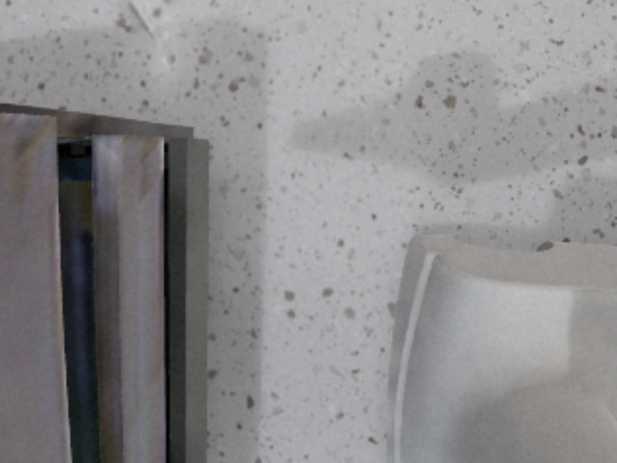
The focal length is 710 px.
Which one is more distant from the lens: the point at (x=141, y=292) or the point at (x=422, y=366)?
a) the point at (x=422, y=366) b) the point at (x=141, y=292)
a
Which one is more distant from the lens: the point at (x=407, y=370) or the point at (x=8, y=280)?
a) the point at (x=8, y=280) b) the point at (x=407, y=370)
b
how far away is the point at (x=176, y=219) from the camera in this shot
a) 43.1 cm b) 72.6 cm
b
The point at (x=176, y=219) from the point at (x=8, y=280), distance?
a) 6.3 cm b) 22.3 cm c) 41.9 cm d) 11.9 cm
c
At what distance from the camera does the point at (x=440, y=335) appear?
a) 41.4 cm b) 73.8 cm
b
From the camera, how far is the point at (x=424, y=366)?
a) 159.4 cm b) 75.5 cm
b
